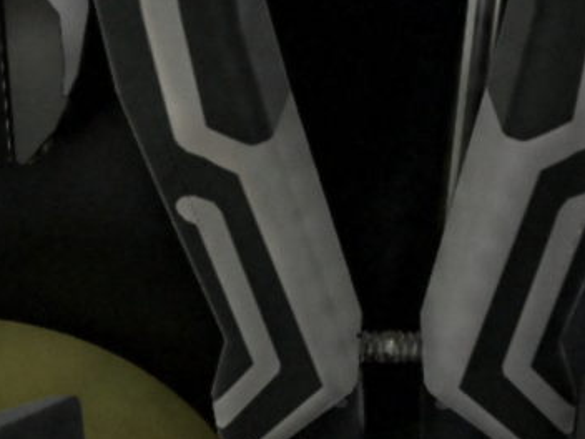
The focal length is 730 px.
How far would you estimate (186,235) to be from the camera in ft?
0.266

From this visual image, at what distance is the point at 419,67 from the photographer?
0.103 m

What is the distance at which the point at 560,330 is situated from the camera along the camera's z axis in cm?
8.2

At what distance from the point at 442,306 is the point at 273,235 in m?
0.023

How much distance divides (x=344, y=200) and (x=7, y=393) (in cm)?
5.5

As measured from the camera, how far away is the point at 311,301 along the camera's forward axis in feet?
0.275

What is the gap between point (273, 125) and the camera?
77 millimetres

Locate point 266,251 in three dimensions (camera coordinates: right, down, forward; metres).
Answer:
(-0.003, 0.004, 0.081)

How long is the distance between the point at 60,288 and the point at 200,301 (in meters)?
0.022

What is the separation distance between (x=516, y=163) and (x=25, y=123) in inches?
2.50

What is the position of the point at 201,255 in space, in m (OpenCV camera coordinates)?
(-0.010, 0.004, 0.082)

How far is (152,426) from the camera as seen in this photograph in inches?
4.55

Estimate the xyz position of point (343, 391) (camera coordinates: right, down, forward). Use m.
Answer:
(0.006, 0.021, 0.090)

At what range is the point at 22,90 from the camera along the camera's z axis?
0.318 feet

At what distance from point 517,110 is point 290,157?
2.5 centimetres

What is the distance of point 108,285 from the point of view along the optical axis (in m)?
0.119

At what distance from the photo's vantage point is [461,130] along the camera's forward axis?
94 mm
